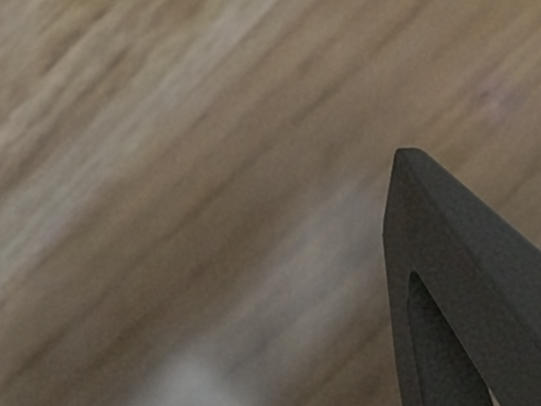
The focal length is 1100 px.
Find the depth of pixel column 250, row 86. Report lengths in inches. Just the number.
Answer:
8.2
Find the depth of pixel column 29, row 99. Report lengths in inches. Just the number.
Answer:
8.0
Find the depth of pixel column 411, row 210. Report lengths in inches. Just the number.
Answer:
4.8
